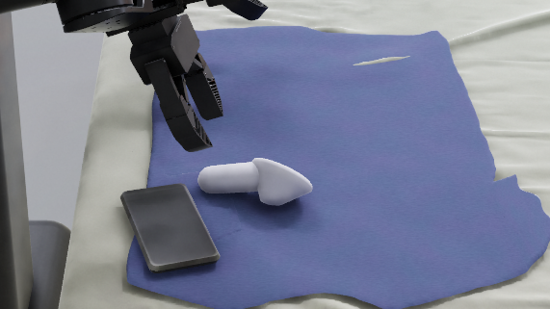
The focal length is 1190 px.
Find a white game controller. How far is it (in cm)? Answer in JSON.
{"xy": [260, 179], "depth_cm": 141.6}
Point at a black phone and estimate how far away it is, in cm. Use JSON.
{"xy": [158, 237], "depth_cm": 134.8}
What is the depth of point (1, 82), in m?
1.385
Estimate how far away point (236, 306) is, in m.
1.271
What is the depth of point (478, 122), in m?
1.610
